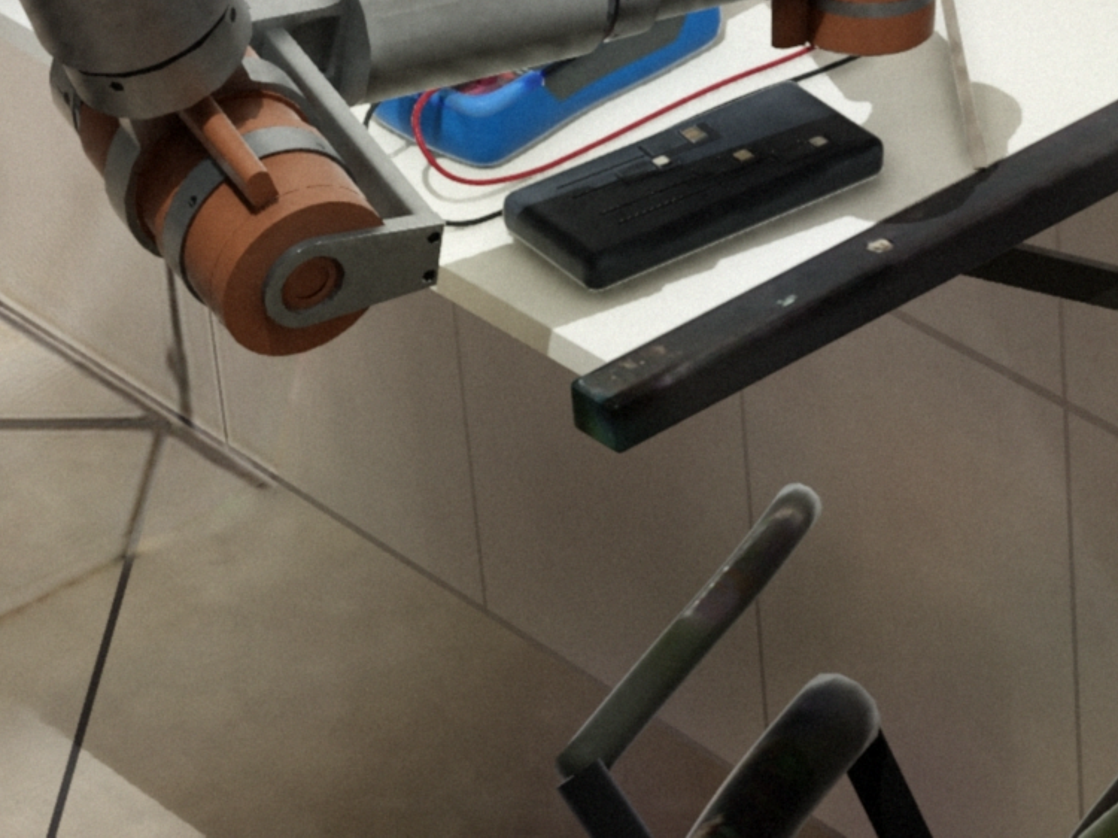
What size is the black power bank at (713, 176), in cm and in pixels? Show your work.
True size: about 14.4 cm
Endpoints: (533, 249), (853, 120)
Size in the image = sqrt((853 - 533)^2 + (249 - 120)^2) = 345 px
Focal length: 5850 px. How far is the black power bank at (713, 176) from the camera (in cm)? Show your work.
Depth = focal length * true size / size in the image = 5850 * 14.4 / 345 = 244.2 cm
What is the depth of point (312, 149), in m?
2.001
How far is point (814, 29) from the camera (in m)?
2.216
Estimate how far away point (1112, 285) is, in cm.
239.3
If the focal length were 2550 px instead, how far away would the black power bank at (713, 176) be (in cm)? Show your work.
Depth = focal length * true size / size in the image = 2550 * 14.4 / 345 = 106.4 cm
